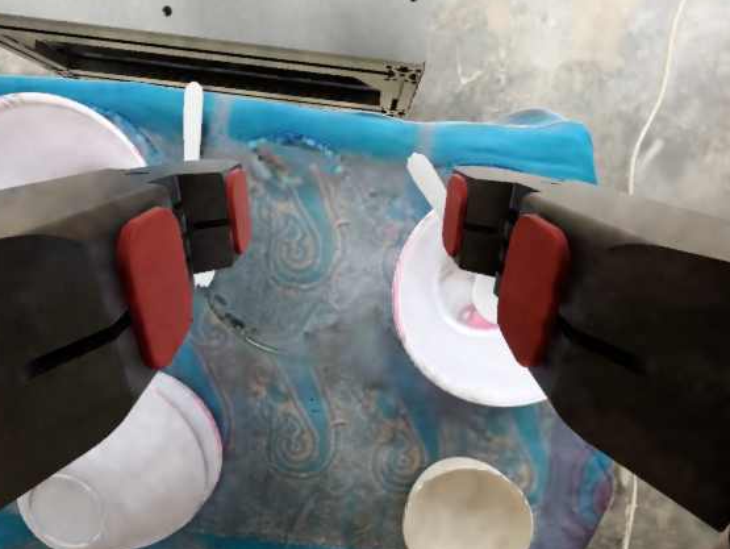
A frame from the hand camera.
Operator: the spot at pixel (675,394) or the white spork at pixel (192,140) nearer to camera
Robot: spot at pixel (675,394)
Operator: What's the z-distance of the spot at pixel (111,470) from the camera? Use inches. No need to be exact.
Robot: 9
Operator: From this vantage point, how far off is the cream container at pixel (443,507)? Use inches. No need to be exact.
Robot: 12
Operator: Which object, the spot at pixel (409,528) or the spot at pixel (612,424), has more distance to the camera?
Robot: spot at pixel (409,528)
